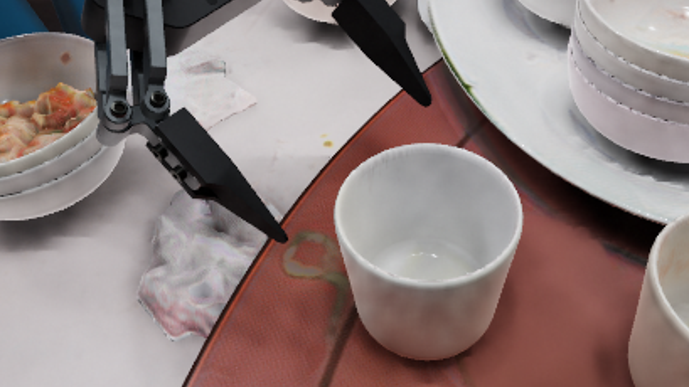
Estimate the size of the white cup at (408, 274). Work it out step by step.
True size: about 8.8 cm
Endpoints: (385, 346), (452, 146)
Size in the image = sqrt((452 - 385)^2 + (346 - 146)^2) = 211 px
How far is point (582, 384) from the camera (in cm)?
28.0
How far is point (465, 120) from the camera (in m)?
0.402
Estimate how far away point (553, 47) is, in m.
0.435
